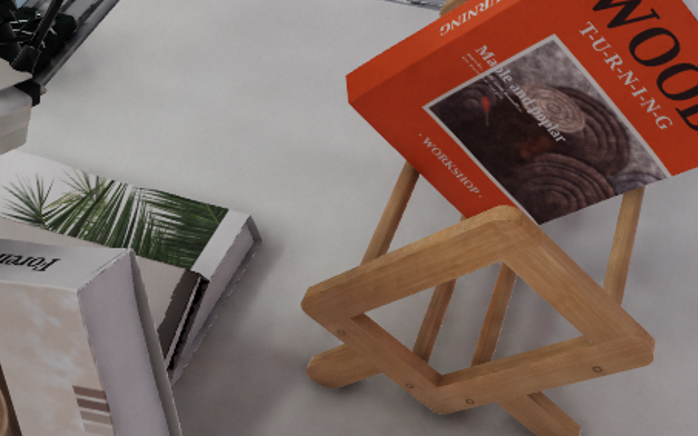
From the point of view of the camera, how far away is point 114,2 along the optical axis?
1.063 m

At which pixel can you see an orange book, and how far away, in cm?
(550,68), 60.5 cm

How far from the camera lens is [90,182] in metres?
0.829

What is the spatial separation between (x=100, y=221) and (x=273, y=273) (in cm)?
14.9

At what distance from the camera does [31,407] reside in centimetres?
47.6

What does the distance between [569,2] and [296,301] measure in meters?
0.348

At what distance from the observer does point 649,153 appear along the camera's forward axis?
0.622 metres

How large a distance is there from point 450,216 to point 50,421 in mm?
432

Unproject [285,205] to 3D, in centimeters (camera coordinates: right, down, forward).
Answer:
(-5.6, -1.1, 84.2)

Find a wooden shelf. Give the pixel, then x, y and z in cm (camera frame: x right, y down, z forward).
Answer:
(604, 328), at (15.5, 6.7, 53.6)

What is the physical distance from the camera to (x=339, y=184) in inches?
33.67

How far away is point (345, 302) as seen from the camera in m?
0.614

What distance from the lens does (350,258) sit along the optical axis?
31.40 inches

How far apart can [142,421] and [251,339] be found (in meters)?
0.269

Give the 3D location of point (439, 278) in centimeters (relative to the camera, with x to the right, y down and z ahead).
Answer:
(5.6, 3.7, 55.6)

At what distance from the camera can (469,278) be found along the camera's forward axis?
0.774m

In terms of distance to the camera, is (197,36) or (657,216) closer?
(657,216)
